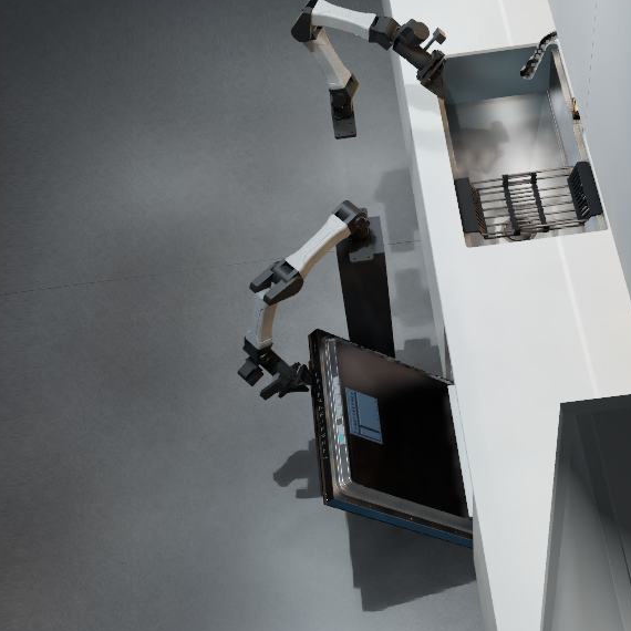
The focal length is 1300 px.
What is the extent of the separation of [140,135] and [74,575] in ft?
6.367

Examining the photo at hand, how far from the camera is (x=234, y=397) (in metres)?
4.560

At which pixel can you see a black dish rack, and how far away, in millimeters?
(474, 210), 3893 millimeters

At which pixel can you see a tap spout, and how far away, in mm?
(536, 59), 3787 mm

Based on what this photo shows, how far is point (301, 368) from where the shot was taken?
392.3 cm

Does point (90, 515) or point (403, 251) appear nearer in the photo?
point (90, 515)

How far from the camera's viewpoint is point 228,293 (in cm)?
482.9

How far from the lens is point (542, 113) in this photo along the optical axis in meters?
4.359

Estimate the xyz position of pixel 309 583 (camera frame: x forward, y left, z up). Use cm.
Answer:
(412.2, 1.9, -85.1)

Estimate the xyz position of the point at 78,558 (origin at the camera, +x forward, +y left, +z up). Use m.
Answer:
(4.262, 0.777, -0.795)

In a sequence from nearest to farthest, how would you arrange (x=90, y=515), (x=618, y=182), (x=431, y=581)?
(x=618, y=182)
(x=431, y=581)
(x=90, y=515)

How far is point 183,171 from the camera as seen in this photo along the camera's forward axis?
5212 millimetres

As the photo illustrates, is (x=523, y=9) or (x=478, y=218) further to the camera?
(x=523, y=9)

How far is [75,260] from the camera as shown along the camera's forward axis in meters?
5.000

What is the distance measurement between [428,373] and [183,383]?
95.2 centimetres

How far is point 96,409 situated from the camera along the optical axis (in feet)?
15.073

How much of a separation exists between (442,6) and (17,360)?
1.969 m

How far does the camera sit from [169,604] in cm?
413.2

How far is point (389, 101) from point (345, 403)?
73.93 inches
